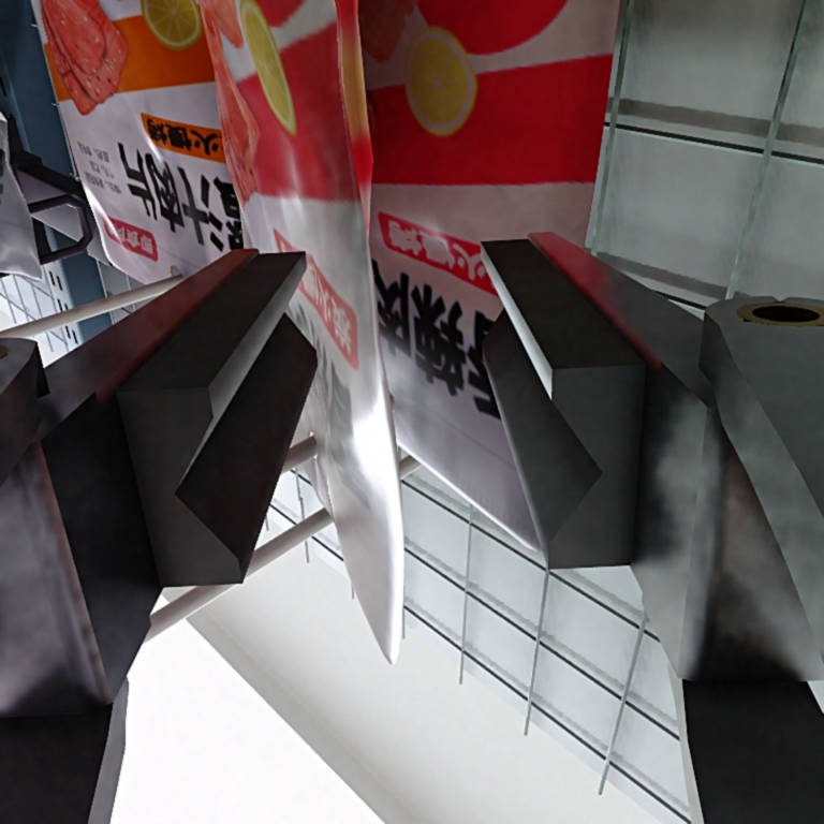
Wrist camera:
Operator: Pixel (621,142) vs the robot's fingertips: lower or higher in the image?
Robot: higher
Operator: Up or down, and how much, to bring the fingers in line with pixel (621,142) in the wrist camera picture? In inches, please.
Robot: up: 0.8 inches
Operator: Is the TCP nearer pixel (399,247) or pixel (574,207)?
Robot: pixel (574,207)
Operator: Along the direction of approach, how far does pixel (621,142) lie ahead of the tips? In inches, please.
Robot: 5.5 inches
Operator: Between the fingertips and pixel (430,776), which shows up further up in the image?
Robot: the fingertips
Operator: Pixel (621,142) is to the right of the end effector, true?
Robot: yes
